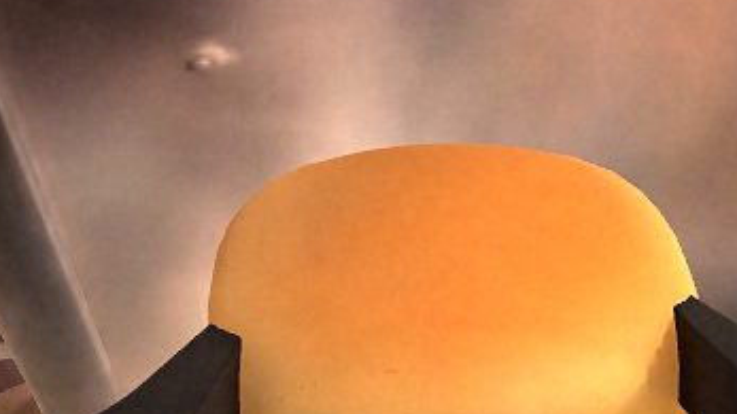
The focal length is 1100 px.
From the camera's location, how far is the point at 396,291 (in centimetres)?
11.4

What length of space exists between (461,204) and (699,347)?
0.03 metres

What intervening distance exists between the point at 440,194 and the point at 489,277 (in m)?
0.01

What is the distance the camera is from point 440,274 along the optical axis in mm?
115

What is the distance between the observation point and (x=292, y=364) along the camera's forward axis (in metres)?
0.11

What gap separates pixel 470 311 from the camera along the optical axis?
112mm

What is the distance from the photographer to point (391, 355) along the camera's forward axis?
0.11 meters

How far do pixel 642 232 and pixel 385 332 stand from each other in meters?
0.03

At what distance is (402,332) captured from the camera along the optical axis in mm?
112

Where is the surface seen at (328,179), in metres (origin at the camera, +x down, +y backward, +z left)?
(-0.003, -0.131, 0.005)

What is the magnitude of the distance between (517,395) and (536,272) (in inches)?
0.53

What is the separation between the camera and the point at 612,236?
0.12 metres

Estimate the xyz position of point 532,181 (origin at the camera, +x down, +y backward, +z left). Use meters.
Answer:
(-0.003, -0.128, -0.019)

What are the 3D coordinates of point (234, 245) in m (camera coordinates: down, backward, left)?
(0.004, -0.128, 0.015)

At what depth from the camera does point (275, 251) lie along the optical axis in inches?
4.78

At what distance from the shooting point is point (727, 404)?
0.10 meters

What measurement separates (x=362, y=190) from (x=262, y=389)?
0.088 ft
